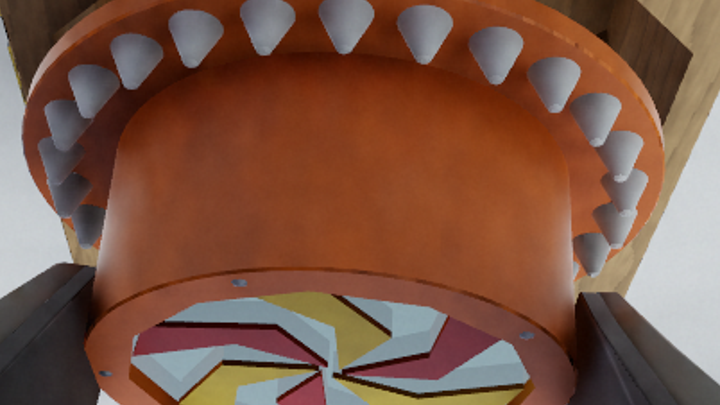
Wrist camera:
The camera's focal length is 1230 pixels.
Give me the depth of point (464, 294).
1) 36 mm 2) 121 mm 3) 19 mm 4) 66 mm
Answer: 2) 121 mm
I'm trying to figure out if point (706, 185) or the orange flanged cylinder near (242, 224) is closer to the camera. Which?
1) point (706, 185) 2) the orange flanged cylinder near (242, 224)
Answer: 2) the orange flanged cylinder near (242, 224)
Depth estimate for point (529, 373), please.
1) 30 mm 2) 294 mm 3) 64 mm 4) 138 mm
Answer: 4) 138 mm
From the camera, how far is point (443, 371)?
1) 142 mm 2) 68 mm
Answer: 1) 142 mm
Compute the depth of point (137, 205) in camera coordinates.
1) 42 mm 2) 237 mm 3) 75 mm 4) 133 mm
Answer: 4) 133 mm
